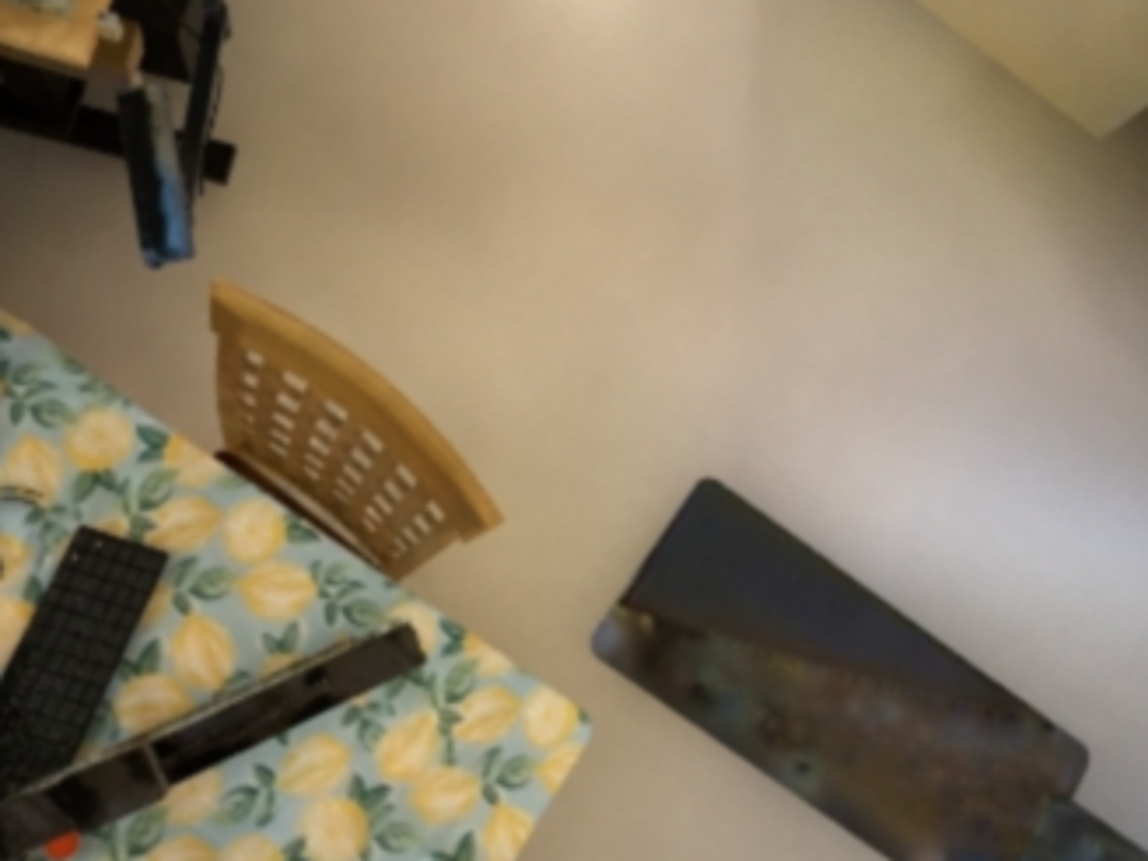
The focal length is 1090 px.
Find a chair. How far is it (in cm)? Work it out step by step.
Position in the image: (264, 334)
Opposite edges: (217, 358), (475, 538)
Size in pixels = √((475 - 217)² + (538 - 358)²) = 315 px
Actual size ≈ 40.3 cm
Depth = focal length · actual size / size in pixels = 1090 · 40.3 / 315 = 139.5 cm
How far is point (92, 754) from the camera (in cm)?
128.1
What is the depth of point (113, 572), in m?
1.316
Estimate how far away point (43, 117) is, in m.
2.039
